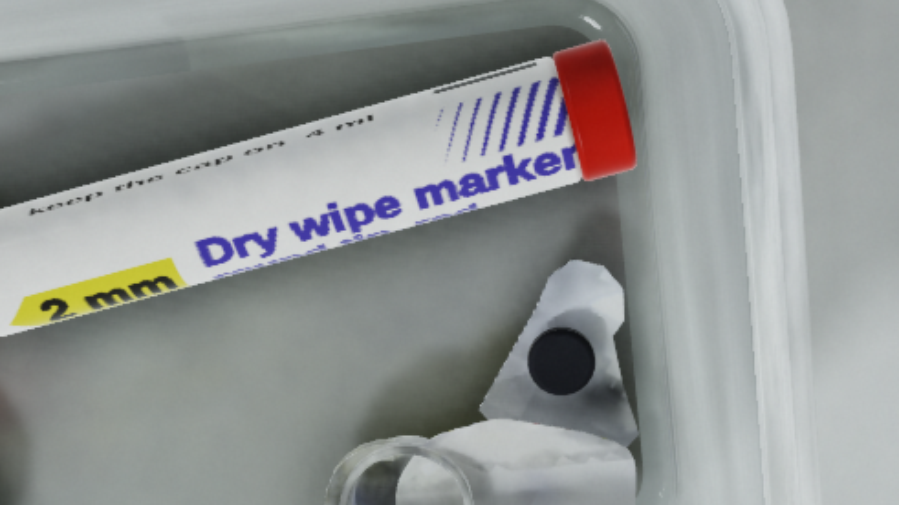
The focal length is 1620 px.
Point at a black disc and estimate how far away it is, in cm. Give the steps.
Position in the image: (564, 357)
Edge pixels: (561, 327), (561, 394)
Size in pixels = 394 - 327 = 67 px
Physical size ~ 1.0 cm
Distance = focal length * physical size / size in pixels = 1620 * 1.0 / 67 = 24.2 cm
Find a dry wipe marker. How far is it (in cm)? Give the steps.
Position in the image: (253, 211)
Edge pixels: (277, 132), (310, 253)
Size in pixels = sqrt((310 - 277)**2 + (253 - 132)**2) = 125 px
Physical size ~ 1.8 cm
Distance = focal length * physical size / size in pixels = 1620 * 1.8 / 125 = 23.3 cm
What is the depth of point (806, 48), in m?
0.238
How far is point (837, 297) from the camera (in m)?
0.247
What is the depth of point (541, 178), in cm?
22.8
